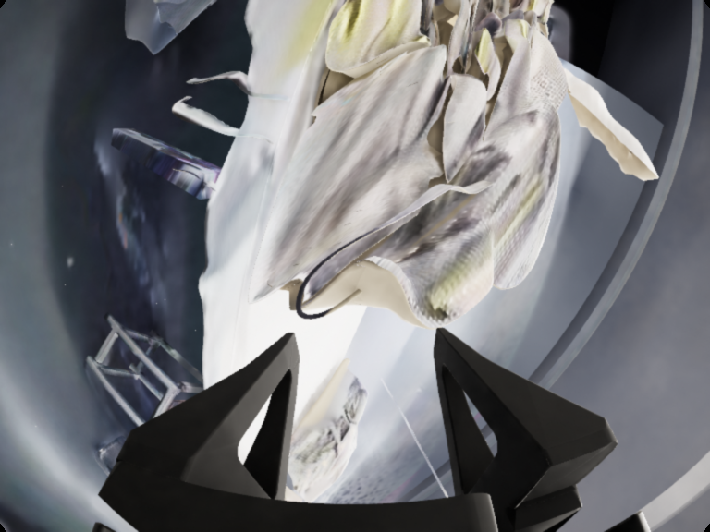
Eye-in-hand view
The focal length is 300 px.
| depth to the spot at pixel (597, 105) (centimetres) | 26.7 |
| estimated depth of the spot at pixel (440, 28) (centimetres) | 31.0 |
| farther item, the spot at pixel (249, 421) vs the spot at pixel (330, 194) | spot at pixel (330, 194) |
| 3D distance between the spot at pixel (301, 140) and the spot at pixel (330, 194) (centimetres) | 8.3 |
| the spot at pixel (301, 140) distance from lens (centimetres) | 34.7 |
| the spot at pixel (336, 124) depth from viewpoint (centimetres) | 32.0 |
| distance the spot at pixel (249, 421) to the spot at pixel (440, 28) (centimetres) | 46.0 |
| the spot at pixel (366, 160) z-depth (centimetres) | 30.5 |
